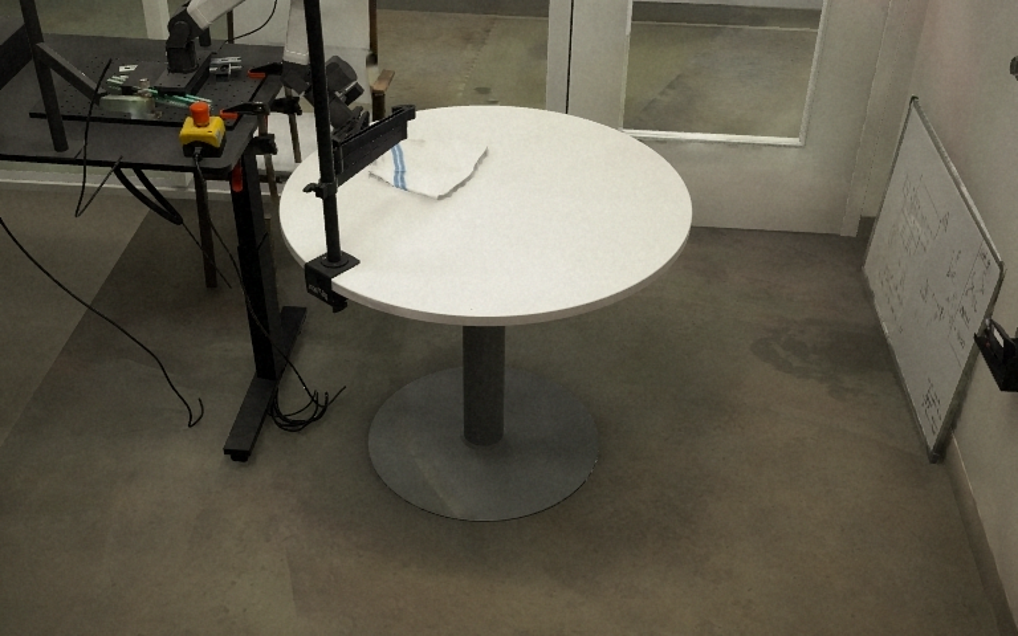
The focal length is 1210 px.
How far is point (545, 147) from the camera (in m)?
2.839
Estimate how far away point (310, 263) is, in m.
2.415
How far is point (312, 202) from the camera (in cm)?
262.0
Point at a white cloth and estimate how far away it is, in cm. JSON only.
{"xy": [432, 179], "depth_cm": 267.7}
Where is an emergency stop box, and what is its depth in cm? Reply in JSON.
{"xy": [198, 146], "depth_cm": 245.8}
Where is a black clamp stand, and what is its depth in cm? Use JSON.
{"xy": [326, 145], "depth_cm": 225.5}
